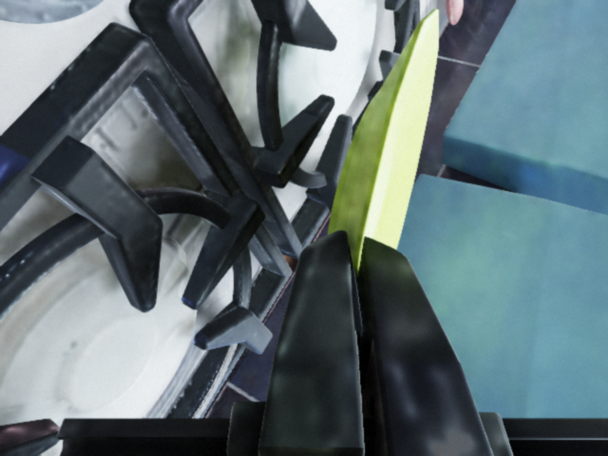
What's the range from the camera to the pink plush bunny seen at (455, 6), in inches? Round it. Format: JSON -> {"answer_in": 12}
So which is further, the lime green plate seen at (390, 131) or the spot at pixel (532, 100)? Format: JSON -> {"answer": "spot at pixel (532, 100)"}
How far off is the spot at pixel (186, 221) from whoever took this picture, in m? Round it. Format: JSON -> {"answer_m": 0.16}
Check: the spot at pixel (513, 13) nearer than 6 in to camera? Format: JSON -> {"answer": false}
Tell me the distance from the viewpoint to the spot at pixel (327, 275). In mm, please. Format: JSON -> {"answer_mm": 92}
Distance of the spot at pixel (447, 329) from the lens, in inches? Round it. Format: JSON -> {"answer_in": 8}
